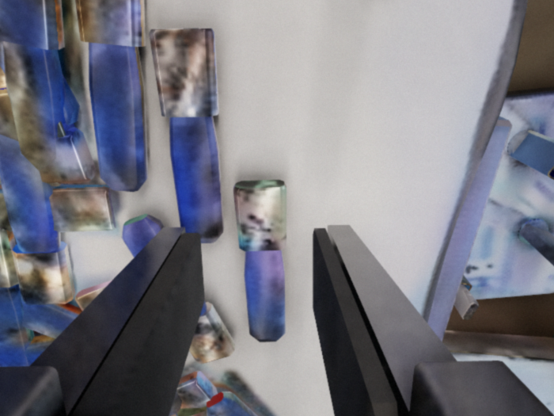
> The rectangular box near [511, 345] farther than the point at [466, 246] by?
Estimated 184 mm.
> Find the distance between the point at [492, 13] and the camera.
85 mm or so.
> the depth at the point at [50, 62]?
Looks like 79 mm.
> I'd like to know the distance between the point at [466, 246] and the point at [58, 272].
Straight line: 127 mm.
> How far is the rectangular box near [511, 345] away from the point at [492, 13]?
Roughly 311 mm.
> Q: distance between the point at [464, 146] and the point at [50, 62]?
approx 99 mm
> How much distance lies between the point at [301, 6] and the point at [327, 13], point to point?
The distance is about 6 mm.
